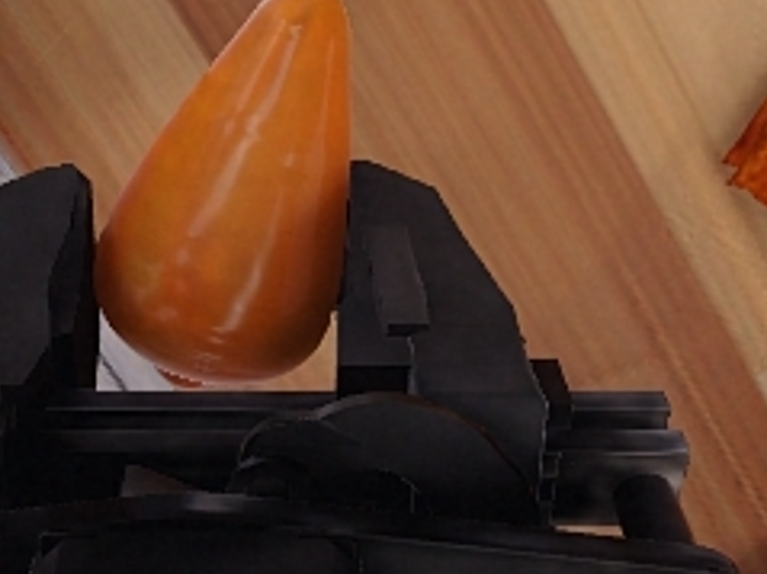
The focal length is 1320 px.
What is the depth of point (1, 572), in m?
0.116
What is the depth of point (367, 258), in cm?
15.1
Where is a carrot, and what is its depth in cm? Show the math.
Location: (194, 287)
Edge pixels: (221, 55), (221, 384)
Size in the image = 384 - 55 = 329 px
Physical size ≈ 4.1 cm
Distance = focal length · physical size / size in the image = 1320 · 4.1 / 329 = 16.4 cm
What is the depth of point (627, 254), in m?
0.239
